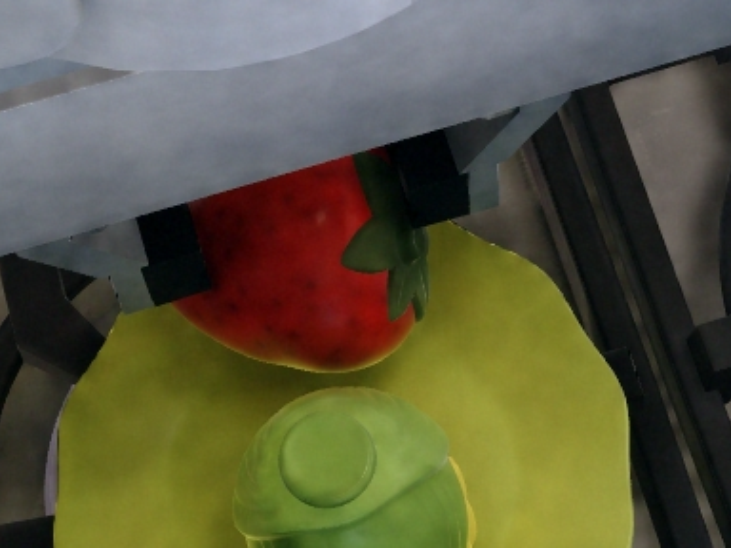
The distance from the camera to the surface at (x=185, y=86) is 29 centimetres.
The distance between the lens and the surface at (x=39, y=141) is 30 centimetres.
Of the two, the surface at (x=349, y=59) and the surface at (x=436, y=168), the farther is the surface at (x=436, y=168).
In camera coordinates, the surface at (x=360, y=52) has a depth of 30 centimetres.
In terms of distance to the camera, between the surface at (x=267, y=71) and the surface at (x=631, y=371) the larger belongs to the surface at (x=631, y=371).
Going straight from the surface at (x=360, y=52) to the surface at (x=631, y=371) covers 12 centimetres.
